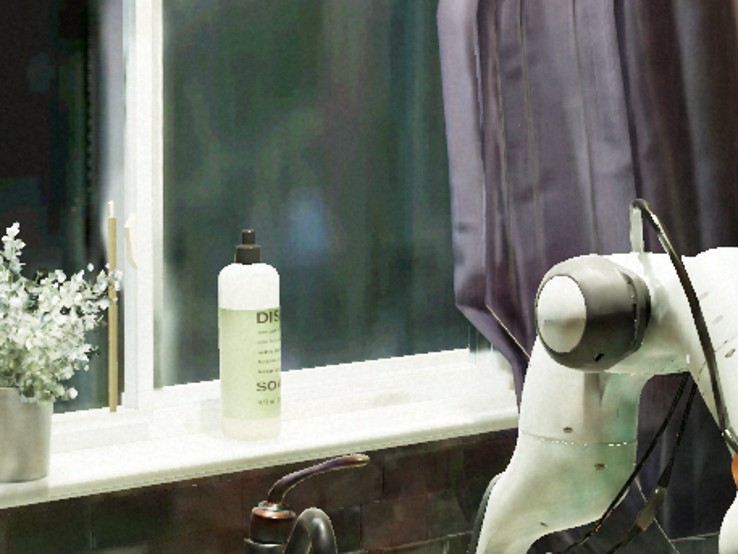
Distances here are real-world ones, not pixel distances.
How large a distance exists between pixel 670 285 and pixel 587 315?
0.078 metres

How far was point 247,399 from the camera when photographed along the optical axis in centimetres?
312.6

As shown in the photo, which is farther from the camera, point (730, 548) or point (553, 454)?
point (553, 454)

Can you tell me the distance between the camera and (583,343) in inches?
107.17

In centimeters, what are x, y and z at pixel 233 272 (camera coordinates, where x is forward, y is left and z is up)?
(312.1, 13.7, 0.5)

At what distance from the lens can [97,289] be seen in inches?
113.60

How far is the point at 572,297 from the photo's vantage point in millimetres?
2726

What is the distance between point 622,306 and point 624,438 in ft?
0.605

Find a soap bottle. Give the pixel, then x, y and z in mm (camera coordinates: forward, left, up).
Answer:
(251, 373), at (3123, 119, -98)

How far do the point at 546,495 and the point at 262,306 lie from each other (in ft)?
1.381

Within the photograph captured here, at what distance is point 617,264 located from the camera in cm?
273.9

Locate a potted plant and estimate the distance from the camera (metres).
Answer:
[2, 451], 2.884 metres

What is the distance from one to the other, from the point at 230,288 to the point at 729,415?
0.672 metres

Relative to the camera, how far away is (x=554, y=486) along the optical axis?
111.89 inches

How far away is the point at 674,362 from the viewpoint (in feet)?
9.115

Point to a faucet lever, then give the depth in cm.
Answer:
[278,524], 299.6 cm

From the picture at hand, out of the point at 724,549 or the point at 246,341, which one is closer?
the point at 724,549

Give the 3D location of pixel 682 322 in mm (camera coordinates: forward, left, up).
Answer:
(2689, -273, -39)

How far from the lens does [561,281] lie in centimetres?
274.1

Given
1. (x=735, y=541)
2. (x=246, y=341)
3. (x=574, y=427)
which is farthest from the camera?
(x=246, y=341)
